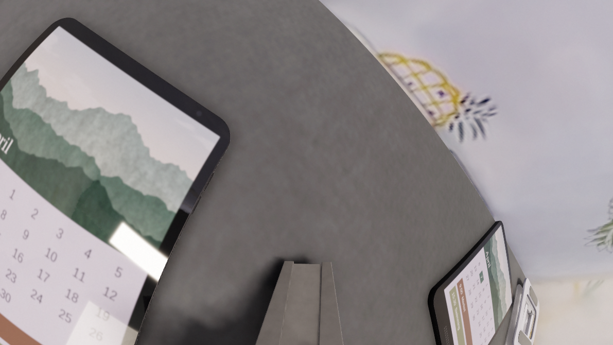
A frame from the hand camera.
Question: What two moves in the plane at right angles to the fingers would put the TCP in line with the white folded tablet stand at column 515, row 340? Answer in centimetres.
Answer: right 27.6 cm; down 21.9 cm

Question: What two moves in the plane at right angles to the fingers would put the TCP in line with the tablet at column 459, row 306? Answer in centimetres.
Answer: right 13.2 cm; down 9.4 cm

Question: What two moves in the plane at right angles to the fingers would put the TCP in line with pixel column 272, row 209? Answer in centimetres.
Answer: left 2.0 cm; up 2.8 cm

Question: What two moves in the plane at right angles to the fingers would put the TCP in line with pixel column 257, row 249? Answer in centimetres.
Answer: left 2.6 cm; up 1.4 cm

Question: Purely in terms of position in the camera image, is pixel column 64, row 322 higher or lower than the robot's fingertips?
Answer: lower

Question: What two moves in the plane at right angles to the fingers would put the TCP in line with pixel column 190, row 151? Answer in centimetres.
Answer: left 5.5 cm; up 6.5 cm

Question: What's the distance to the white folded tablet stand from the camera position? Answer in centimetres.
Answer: ~27.9 cm

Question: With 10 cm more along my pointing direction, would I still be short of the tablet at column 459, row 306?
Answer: no

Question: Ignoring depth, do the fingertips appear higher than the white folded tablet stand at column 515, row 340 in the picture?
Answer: yes

